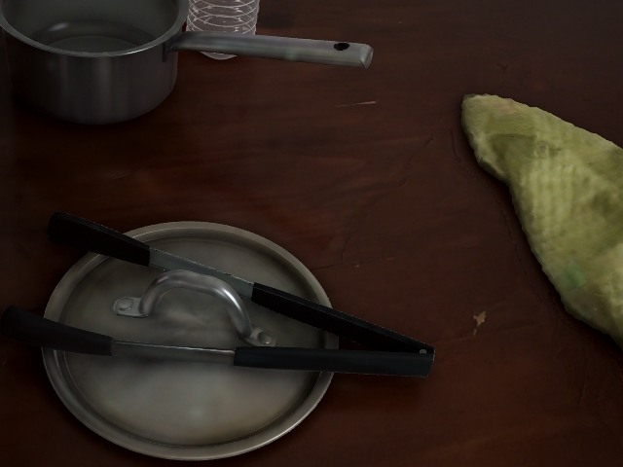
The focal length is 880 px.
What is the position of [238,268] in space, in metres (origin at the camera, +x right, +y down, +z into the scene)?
(-0.051, 0.024, 0.619)

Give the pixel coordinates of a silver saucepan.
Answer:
(78, 53)

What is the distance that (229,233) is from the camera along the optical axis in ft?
2.107

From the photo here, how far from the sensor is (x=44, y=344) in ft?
1.780

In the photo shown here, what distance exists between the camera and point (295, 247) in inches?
25.72

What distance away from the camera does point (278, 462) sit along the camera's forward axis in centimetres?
52.9

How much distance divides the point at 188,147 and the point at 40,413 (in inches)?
10.39

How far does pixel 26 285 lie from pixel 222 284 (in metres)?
0.146

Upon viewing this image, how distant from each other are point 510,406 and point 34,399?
0.995 feet

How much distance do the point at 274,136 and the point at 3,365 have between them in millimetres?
297

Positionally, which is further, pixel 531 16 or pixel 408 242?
pixel 531 16

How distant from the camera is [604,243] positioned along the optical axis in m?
0.668

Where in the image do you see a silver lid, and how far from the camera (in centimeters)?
(171, 428), 53.0 centimeters

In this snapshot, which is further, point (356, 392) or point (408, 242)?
point (408, 242)

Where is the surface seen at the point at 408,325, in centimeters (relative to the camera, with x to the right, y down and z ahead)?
(6.8, 6.4, 61.6)

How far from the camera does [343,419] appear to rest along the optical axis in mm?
556

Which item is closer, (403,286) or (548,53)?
(403,286)

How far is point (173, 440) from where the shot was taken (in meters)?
0.527

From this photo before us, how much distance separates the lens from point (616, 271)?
0.632 metres
